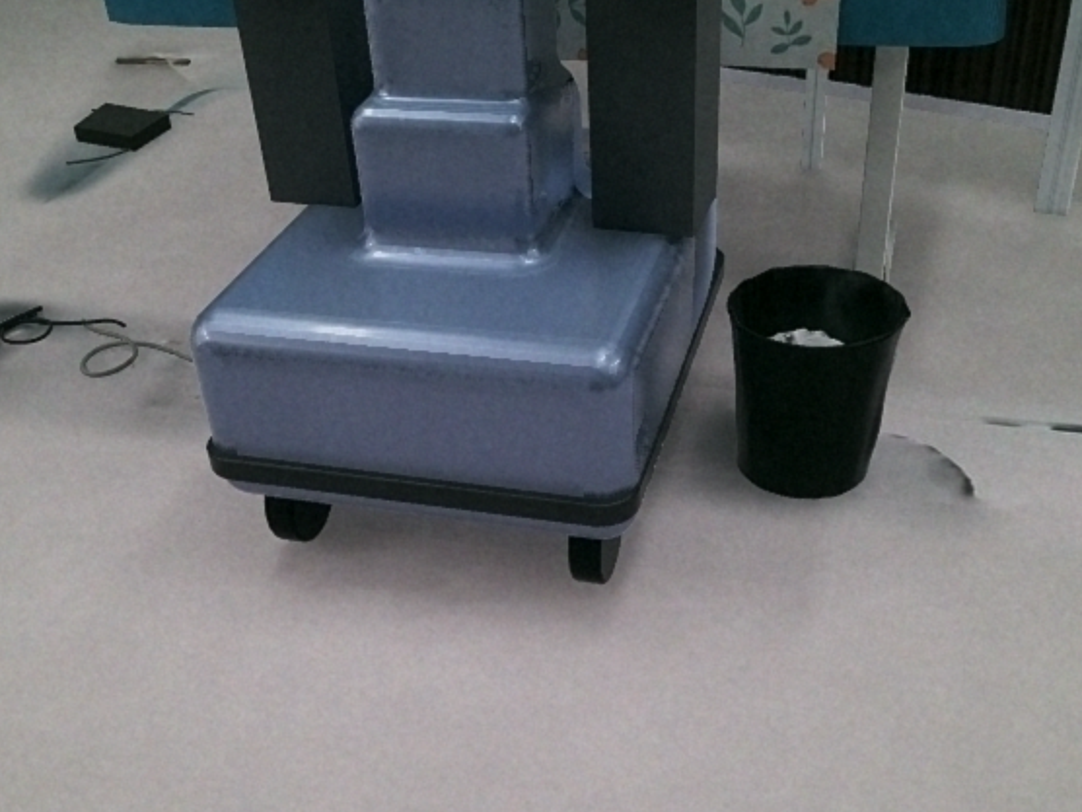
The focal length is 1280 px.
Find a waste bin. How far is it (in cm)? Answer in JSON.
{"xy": [814, 409], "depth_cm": 179.4}
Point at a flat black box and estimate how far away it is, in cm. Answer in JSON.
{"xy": [113, 123], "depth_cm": 330.4}
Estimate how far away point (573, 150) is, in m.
1.806
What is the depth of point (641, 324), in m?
1.568
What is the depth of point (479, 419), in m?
1.564
